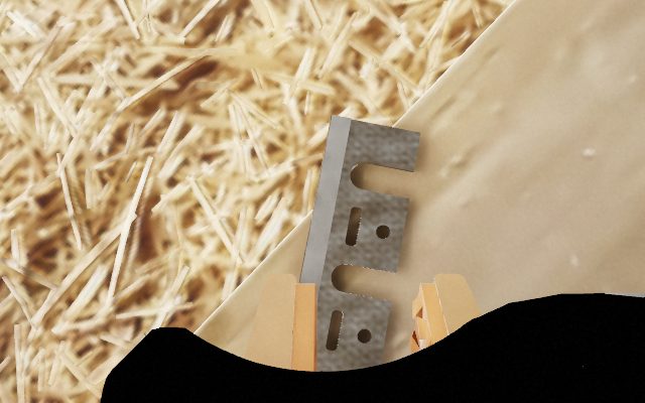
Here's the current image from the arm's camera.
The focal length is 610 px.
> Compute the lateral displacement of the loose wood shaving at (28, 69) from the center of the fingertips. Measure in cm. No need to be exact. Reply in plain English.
Maybe 12 cm to the left.
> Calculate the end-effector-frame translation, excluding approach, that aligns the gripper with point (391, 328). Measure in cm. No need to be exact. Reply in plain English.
About 1 cm to the right and 5 cm down.
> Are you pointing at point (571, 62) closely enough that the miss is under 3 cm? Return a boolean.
False
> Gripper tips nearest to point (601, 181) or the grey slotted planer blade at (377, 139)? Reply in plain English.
closer: the grey slotted planer blade
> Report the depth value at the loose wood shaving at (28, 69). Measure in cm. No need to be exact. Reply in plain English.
That's 23 cm.
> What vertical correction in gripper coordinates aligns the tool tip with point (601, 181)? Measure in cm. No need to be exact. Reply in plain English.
The gripper's vertical error to point (601, 181), expressed in its own frame, is 2 cm down.
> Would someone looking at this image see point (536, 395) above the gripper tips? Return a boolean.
False.
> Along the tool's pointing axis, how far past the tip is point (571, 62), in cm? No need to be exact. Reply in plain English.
10 cm along the approach axis.
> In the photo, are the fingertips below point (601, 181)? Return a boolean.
True.
